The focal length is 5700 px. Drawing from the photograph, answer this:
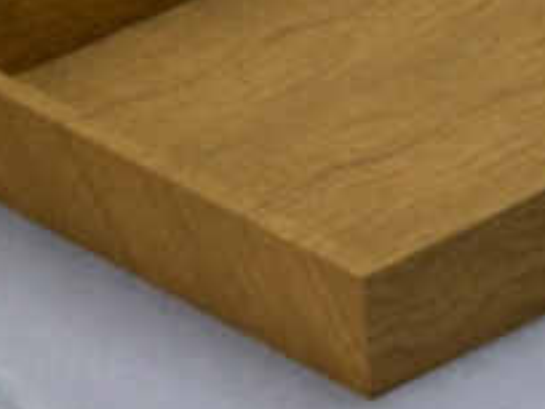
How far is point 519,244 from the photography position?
1.56 meters

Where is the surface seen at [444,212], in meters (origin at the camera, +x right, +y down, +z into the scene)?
(0.049, 0.002, 1.627)

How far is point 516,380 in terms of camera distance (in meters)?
1.55

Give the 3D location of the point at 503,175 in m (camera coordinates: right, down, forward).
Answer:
(0.067, -0.008, 1.644)

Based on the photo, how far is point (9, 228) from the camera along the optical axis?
1.65 m

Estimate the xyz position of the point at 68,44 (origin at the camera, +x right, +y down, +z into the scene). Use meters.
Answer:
(-0.062, -0.049, 1.732)

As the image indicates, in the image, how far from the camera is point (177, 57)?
1.73 meters

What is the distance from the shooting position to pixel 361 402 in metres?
1.54

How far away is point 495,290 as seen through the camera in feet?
5.12

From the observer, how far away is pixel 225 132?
168.1 cm

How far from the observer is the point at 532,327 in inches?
61.98

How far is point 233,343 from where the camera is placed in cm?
157.9
